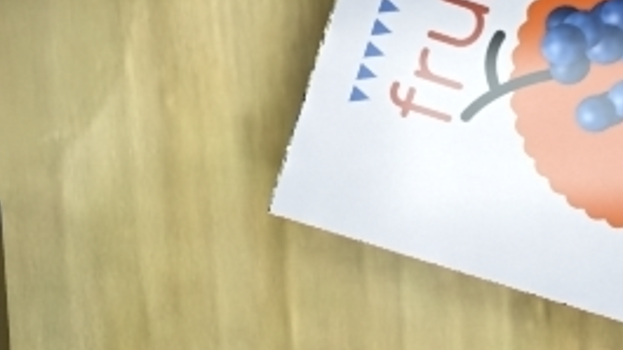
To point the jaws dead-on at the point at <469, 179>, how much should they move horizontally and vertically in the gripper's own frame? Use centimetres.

right 1.9 and down 1.8

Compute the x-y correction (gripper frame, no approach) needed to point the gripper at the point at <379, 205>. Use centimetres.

right 0.2 and down 2.3

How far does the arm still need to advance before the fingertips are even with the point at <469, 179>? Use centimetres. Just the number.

9.7

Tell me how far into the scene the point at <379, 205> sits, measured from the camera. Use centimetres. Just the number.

26.0

